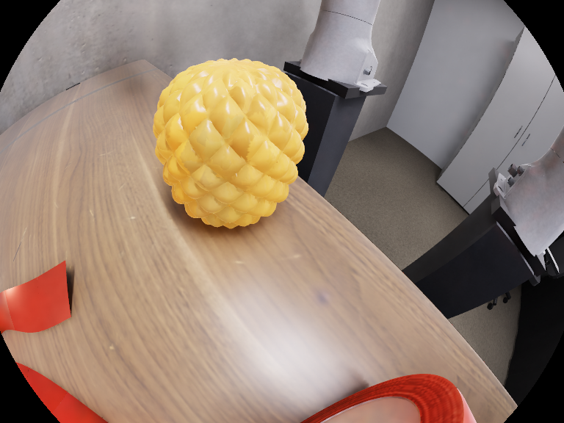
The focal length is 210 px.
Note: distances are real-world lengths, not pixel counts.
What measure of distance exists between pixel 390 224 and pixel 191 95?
59.23 inches

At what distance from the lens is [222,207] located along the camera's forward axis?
0.100 m

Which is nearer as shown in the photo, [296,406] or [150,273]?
[296,406]

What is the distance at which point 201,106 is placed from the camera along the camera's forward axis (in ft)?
0.226

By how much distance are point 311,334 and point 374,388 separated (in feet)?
0.157

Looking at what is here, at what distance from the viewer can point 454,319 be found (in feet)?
3.073

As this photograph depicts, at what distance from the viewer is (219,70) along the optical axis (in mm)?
73

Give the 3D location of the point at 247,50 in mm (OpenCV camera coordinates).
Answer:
(-138, -652, 673)

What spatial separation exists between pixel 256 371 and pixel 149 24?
2.668 ft

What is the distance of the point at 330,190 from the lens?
1.441 m

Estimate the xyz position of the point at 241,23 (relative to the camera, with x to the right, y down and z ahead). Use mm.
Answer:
(-151, -707, 563)

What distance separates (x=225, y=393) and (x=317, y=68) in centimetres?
46.2

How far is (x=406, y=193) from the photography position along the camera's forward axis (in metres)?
1.588

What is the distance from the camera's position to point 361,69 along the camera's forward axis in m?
0.321

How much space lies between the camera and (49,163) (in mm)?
146

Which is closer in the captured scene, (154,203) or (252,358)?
(252,358)
